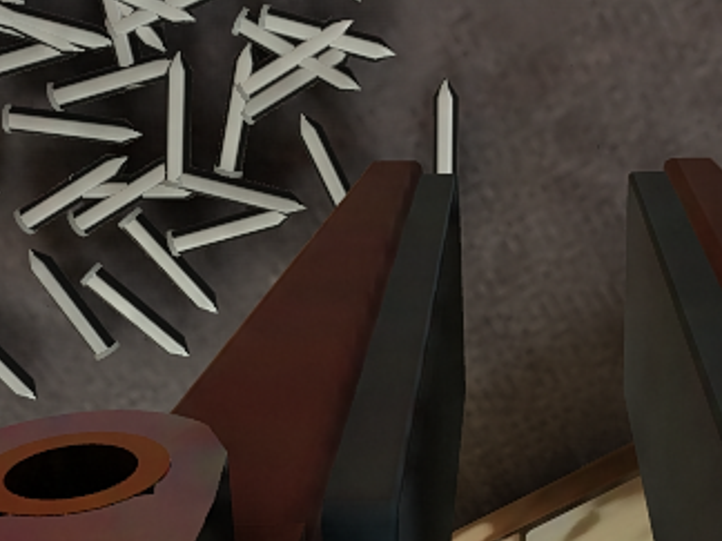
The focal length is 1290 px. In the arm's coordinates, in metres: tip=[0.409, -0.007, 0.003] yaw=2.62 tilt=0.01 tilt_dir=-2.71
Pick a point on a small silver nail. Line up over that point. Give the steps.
Small silver nail: at (444, 96)
Where the gripper would land: (535, 183)
Error right in the image: about -0.010 m
Error up in the image: about 0.009 m
Image right, in the arm's axes = (cos(yaw), sin(yaw)) = (cos(2.62), sin(2.62)) = (-0.867, 0.498)
Image up, in the arm's axes = (-sin(yaw), cos(yaw)) = (-0.498, -0.867)
Move = error right * image right + error up * image up = -0.010 * (-0.867, 0.498) + 0.009 * (-0.498, -0.867) = (0.004, -0.013) m
New position = tip + move = (0.409, -0.007) + (0.004, -0.013) = (0.413, -0.020) m
Distance to move = sqrt(0.004^2 + (-0.013)^2) = 0.014 m
Lined up before moving (within 0.02 m)? 0.014 < 0.02, so yes
